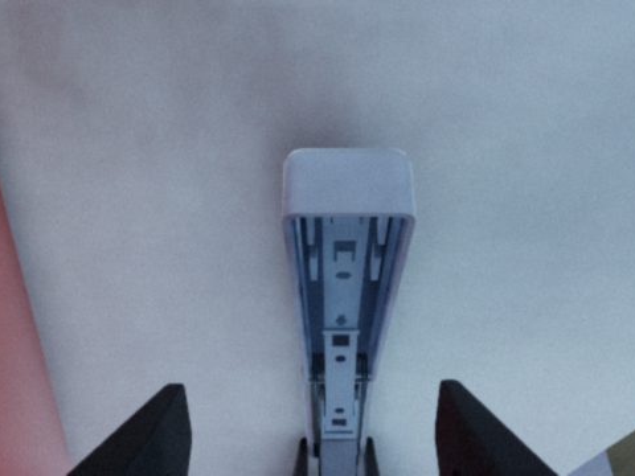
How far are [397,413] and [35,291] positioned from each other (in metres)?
0.154

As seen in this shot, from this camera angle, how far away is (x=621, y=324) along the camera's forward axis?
8.07 inches

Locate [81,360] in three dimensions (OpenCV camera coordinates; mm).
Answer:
(-88, 46, 228)

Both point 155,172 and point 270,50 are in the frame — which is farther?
point 155,172

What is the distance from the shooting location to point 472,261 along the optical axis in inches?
7.03

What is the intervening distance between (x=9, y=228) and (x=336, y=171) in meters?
0.110

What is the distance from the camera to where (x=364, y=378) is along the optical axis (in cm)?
19.2

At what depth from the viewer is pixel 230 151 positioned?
0.481 ft

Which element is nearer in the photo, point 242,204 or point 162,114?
point 162,114

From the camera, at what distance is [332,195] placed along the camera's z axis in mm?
100

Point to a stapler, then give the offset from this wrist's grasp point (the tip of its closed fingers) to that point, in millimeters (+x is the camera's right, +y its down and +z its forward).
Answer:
[343, 321], offset (8, -8, 57)

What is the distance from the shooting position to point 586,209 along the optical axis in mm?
161

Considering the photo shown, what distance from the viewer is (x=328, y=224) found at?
0.118m

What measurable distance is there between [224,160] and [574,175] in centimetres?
8.8

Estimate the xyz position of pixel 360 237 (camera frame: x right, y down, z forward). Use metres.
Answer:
(0.009, 0.000, 0.123)

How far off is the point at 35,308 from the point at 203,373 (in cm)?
6.6

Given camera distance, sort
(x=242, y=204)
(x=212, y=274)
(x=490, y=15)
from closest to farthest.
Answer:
(x=490, y=15) < (x=242, y=204) < (x=212, y=274)

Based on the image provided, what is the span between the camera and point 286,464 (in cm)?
31.3
